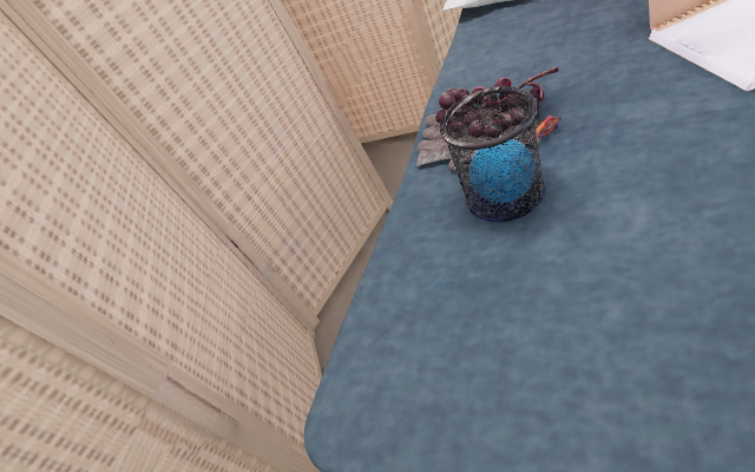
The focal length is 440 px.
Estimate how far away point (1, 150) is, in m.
0.54
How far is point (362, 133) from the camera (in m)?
1.95
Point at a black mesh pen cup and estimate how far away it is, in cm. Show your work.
Location: (534, 197)
Opposite edges: (485, 88), (498, 221)
Apparent size = sqrt((498 - 485)^2 + (221 - 88)^2) = 134 px
Real size: about 12.9 cm
Distance from the camera = focal length * real size / apparent size = 440 * 12.9 / 134 = 42.4 cm
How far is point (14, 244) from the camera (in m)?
0.49
